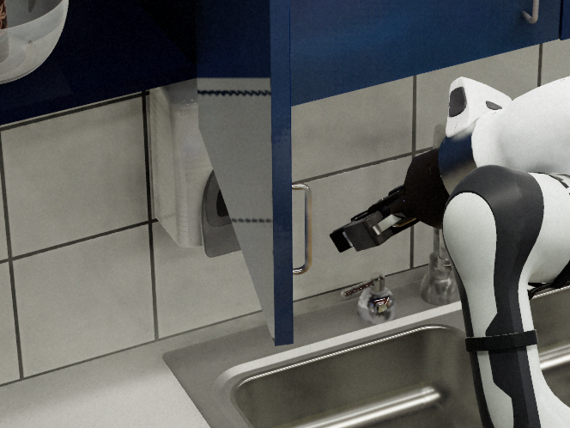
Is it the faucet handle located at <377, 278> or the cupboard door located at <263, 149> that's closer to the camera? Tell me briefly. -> Closer: the cupboard door
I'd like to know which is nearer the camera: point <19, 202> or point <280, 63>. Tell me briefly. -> Point <280, 63>, it seems.
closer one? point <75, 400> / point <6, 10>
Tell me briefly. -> It looks like point <6, 10> is nearer.
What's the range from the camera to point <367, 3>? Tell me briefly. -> Depth: 2.70 metres.
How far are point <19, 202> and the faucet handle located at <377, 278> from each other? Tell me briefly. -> Close to 0.54 metres.
